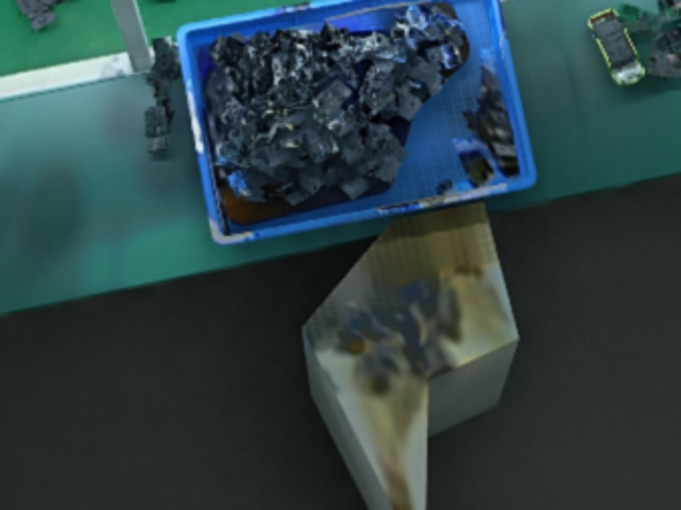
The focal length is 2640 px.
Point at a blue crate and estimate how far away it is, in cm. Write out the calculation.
Location: (448, 164)
Edges: (193, 137), (515, 78)
Span in the image = sqrt((515 - 193)**2 + (137 - 78)**2) = 327 px
Physical span ~ 56.4 cm
Depth = focal length * physical span / span in the image = 2640 * 56.4 / 327 = 455.3 cm
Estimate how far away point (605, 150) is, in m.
4.596
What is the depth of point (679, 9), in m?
4.654
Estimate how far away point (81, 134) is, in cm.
456.5
